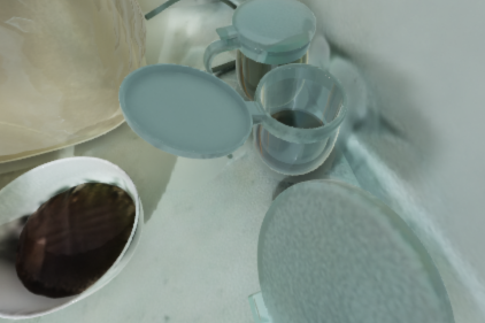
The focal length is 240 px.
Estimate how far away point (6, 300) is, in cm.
16.1
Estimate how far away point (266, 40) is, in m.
0.225
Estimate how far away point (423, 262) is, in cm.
6.6
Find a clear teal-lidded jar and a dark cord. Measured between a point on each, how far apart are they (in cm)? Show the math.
Clear teal-lidded jar: at (194, 122), depth ≈ 16.3 cm
Dark cord: at (170, 1), depth ≈ 35.3 cm
Offset across the image ≈ 23.4 cm
Depth offset = 35.3 - 16.3 = 19.0 cm
Distance = √(offset across the image² + depth offset²) = √(23.4² + 19.0²) = 30.1 cm
